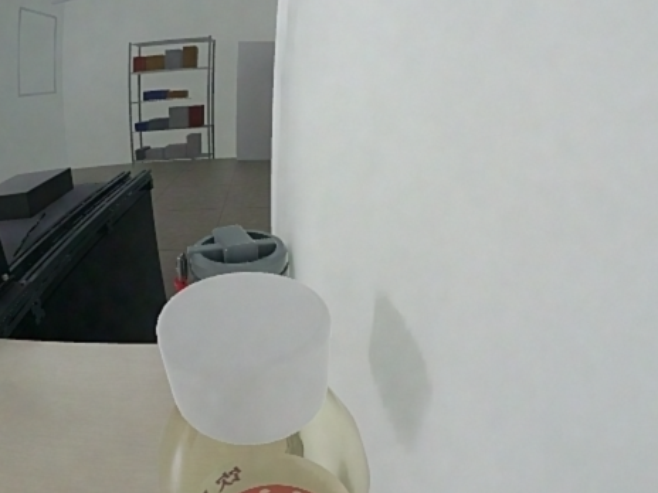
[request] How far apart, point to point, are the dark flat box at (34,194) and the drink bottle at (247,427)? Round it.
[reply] 101 centimetres
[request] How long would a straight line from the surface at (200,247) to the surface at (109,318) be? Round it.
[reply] 62 centimetres
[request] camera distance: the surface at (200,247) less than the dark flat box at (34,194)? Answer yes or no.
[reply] yes
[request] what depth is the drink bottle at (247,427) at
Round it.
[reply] 5 centimetres
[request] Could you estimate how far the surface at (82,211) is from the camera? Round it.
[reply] 73 centimetres
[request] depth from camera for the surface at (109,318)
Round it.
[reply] 72 centimetres
